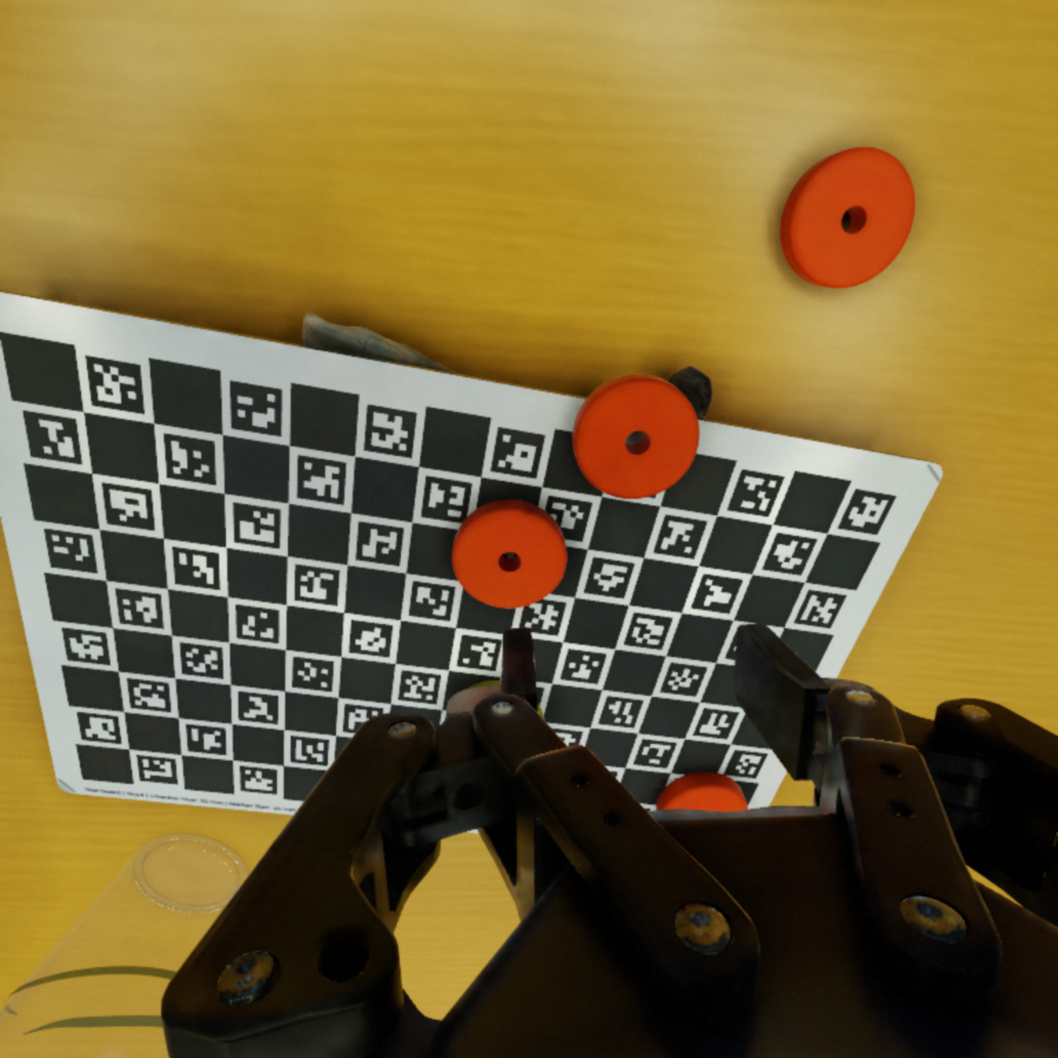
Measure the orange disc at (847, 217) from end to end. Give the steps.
Physical size: about 3.9 cm
Endpoints: (781, 217), (913, 217)
Size in the image = 913 - 781 = 132 px
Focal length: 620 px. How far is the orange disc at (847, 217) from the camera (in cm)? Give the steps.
Depth = focal length * physical size / size in the image = 620 * 3.9 / 132 = 18.3 cm
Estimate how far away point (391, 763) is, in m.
0.102
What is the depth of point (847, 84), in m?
0.179
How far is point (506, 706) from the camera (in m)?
0.119
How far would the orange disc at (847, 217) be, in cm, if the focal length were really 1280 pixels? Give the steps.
Depth = focal length * physical size / size in the image = 1280 * 3.9 / 132 = 37.8 cm
